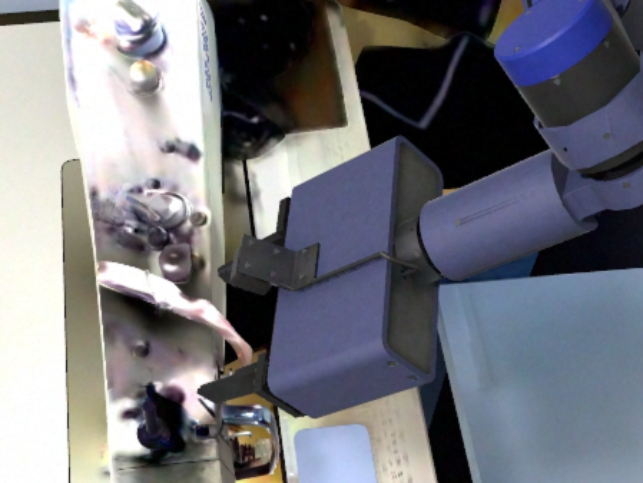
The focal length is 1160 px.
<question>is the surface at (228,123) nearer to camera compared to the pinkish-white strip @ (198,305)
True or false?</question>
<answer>false</answer>
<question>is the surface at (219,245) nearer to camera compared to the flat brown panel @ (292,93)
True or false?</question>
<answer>true</answer>
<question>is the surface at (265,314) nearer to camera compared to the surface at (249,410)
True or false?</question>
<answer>false</answer>
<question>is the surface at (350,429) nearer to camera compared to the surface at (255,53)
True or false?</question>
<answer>true</answer>
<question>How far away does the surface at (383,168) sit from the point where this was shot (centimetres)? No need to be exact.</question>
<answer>It's roughly 68 centimetres from the lens.</answer>
